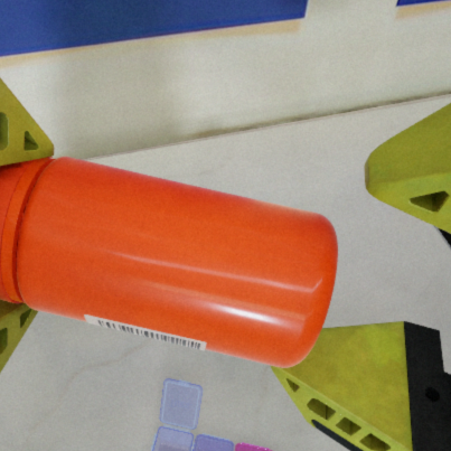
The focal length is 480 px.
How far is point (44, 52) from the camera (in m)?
0.506
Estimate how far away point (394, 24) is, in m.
0.609
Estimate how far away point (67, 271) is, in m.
0.140
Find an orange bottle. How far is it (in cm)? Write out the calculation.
Position in the image: (115, 268)
Edge pixels: (19, 227), (331, 297)
Apparent span = sqrt((331 - 19)^2 + (297 - 227)^2) = 320 px
Real span: about 9.1 cm
Distance = focal length * real span / apparent span = 480 * 9.1 / 320 = 13.7 cm
